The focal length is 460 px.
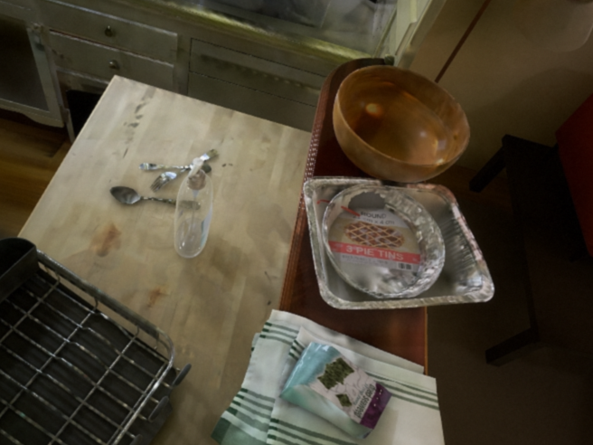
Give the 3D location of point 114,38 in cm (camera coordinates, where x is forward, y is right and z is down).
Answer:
(152.0, -61.9, -62.6)

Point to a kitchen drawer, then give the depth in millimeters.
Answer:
(93,24), 1487 millimeters

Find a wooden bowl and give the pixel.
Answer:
(425, 126)

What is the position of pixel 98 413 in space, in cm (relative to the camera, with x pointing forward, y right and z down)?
(72.0, -31.6, 30.6)

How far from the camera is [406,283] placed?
85.1cm

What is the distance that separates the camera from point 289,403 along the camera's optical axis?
0.682 metres

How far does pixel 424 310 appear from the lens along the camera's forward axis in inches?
33.03

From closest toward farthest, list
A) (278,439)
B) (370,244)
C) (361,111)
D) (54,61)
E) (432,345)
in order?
(278,439) < (370,244) < (361,111) < (54,61) < (432,345)

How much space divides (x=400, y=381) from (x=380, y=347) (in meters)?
0.061

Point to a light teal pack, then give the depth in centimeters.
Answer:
[350,401], 66.5 centimeters

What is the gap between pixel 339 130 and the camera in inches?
35.29

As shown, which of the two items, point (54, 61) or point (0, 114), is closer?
point (54, 61)

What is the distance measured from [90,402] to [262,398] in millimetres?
293

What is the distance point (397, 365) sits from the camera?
30.11 inches

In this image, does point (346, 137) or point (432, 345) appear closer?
point (346, 137)

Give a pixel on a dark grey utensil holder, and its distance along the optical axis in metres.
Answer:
(20, 261), 0.718 metres

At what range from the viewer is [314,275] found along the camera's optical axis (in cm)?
82.7

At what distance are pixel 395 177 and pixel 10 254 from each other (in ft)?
2.309

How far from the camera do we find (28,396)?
28.23 inches

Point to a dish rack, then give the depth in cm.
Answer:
[92, 292], 79.2 cm

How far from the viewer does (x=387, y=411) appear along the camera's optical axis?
2.362ft

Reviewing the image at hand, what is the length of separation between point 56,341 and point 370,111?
0.789 meters
